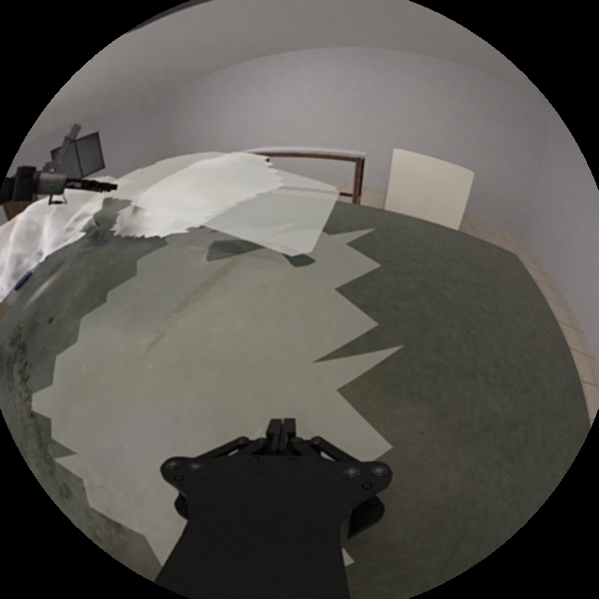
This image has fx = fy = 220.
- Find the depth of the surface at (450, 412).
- about 0.129 m
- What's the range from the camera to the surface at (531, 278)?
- about 0.270 m
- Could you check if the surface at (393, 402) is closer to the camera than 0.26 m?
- yes
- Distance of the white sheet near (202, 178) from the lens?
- about 0.374 m
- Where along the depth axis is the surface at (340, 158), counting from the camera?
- about 1.526 m
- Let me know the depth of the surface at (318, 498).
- about 0.049 m
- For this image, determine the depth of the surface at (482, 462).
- about 0.091 m
